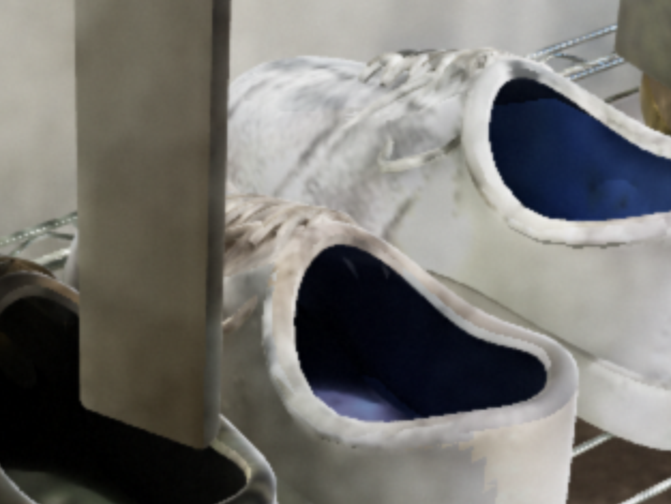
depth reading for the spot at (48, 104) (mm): 913
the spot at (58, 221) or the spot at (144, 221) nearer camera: spot at (144, 221)
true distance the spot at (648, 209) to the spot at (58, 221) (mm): 235
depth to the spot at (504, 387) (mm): 696
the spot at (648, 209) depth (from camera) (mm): 815
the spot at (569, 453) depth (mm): 650
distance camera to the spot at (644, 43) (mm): 316
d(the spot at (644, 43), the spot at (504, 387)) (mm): 387
